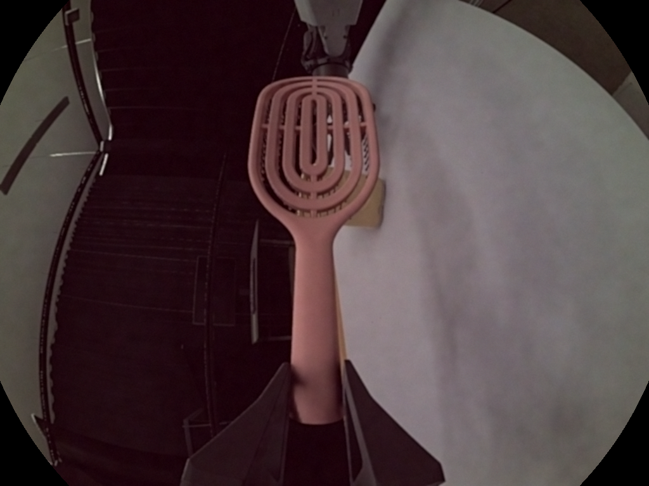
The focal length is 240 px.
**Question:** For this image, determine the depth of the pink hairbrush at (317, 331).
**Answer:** Around 0.114 m.

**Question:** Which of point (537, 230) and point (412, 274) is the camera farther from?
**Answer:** Point (412, 274) lies farther out.

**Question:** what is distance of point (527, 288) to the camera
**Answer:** Estimated at 0.141 m.

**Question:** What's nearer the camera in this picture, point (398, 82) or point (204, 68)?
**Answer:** The closer one is point (398, 82).

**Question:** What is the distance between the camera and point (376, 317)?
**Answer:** The depth is 0.347 m.

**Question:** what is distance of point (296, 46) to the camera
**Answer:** Somewhere near 1.063 m.

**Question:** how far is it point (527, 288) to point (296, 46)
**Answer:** 1.514 m or so.

